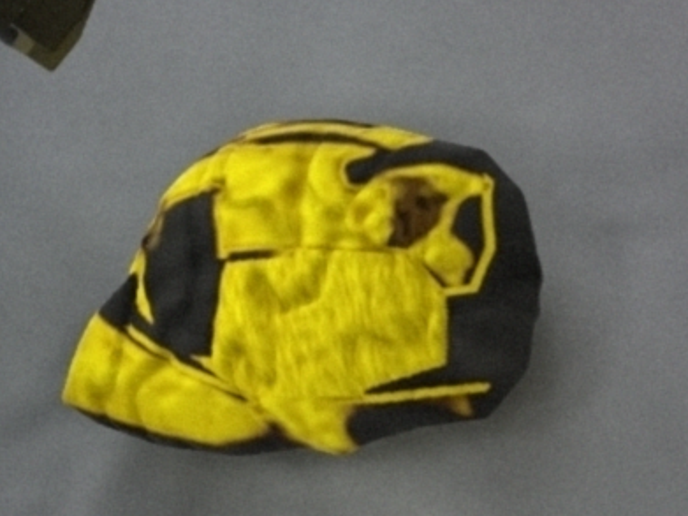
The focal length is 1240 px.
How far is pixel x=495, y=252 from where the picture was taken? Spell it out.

four hundred seventy-eight millimetres

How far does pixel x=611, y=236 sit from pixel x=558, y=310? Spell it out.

fifty millimetres

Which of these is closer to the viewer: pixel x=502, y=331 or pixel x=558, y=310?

pixel x=502, y=331

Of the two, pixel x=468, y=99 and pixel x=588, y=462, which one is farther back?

pixel x=468, y=99

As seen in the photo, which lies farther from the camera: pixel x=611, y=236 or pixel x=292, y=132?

pixel x=611, y=236

